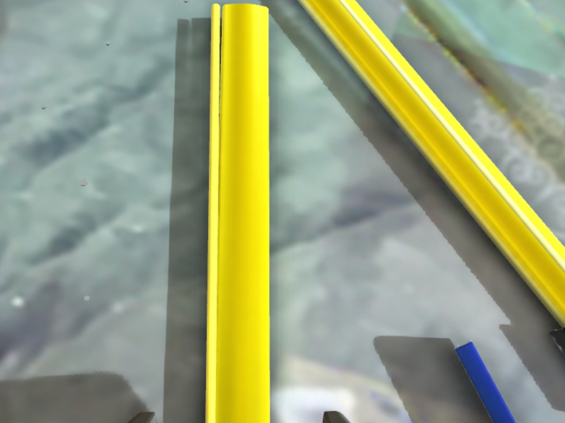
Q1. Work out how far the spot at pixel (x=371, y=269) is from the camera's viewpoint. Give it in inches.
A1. 5.6

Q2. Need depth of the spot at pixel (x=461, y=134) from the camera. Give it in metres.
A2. 0.142

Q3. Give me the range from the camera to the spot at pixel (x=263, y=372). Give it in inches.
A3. 4.9

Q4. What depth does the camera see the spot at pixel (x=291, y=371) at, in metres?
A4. 0.132

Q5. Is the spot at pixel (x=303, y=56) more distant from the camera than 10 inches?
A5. No.

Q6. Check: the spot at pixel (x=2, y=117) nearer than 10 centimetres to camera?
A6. No.

